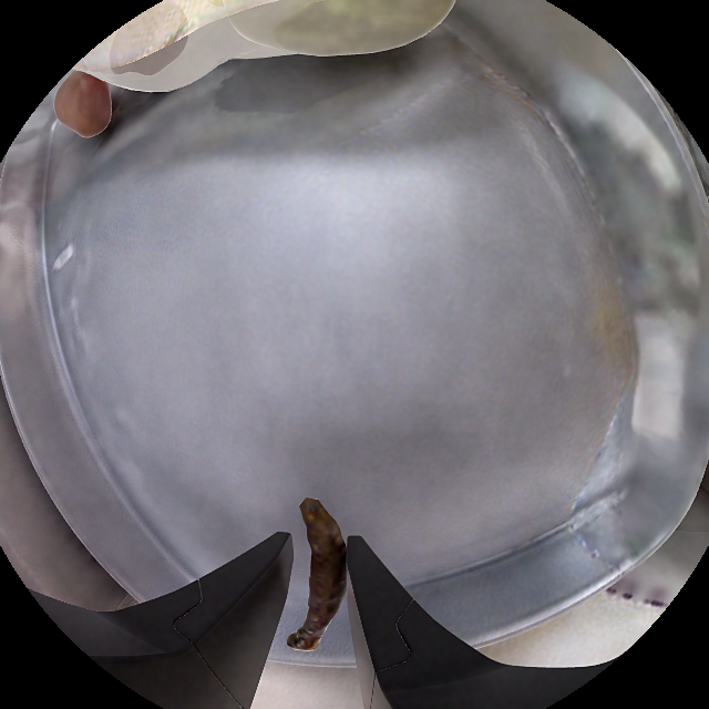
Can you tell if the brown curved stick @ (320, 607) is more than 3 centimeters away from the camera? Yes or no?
Yes
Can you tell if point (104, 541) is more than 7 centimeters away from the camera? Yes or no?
Yes
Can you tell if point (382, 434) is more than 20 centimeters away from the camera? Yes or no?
No
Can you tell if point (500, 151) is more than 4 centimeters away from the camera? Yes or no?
Yes
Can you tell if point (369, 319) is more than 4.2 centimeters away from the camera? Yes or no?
Yes
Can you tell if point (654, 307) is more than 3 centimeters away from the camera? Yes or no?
Yes
